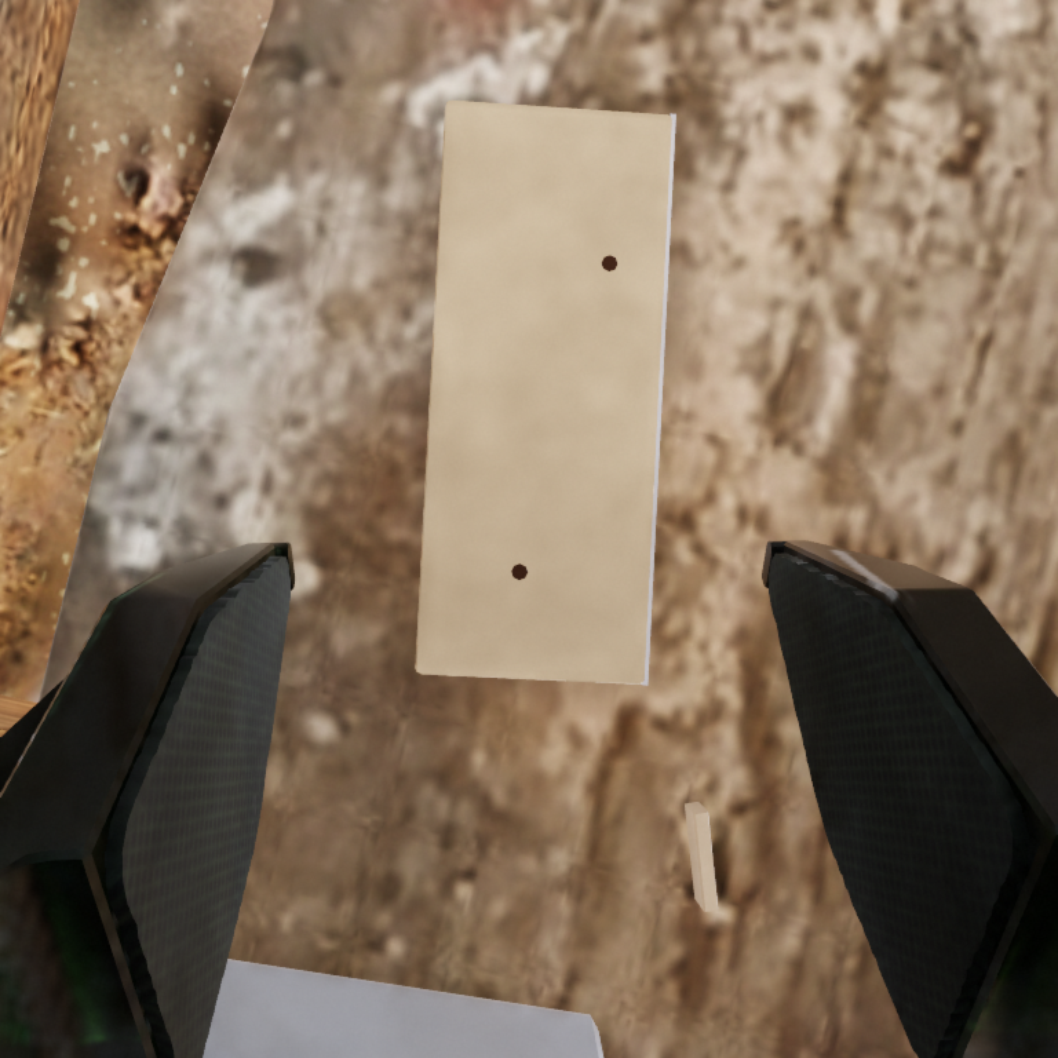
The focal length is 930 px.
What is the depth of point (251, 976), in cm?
11.7
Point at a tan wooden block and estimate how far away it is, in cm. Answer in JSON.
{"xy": [500, 564], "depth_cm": 11.3}
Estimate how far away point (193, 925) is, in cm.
6.9
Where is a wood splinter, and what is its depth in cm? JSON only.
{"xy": [700, 868], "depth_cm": 12.1}
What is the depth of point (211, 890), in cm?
7.3
